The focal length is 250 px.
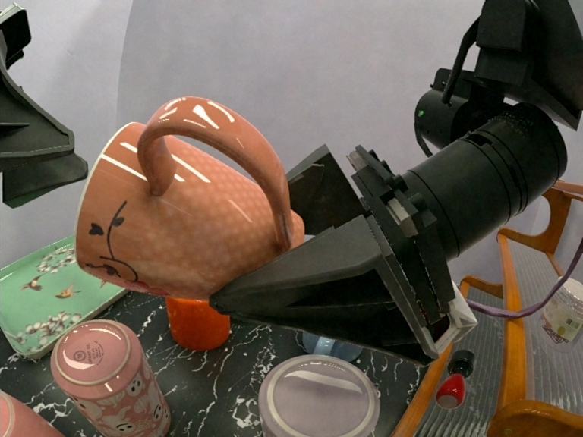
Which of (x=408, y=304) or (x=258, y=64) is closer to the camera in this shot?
(x=408, y=304)

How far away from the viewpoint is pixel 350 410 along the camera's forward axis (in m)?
0.158

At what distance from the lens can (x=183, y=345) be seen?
0.287 m

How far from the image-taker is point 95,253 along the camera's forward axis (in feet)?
0.253

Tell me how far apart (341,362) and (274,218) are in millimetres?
181

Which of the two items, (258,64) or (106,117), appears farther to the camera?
(106,117)

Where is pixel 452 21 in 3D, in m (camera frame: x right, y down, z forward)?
(0.350, -0.430, 0.350)

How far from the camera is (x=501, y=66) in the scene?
0.078 m

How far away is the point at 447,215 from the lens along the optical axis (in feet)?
0.334

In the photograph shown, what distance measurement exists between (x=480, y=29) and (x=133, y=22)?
85.2 cm

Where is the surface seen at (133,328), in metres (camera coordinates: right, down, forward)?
(-0.233, 0.163, 0.296)

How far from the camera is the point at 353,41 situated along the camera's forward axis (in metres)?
0.419

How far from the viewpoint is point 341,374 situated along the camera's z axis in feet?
0.640

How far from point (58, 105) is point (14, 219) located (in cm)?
29.8

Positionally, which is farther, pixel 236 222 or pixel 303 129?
pixel 303 129

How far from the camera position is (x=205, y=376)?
253mm

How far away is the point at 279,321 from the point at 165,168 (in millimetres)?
81

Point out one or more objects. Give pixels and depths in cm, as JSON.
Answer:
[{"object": "pink patterned mug", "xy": [108, 399], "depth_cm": 11.0}, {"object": "clear plastic container", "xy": [556, 319], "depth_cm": 11.6}, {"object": "terracotta mug", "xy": [163, 221], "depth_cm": 8.5}]
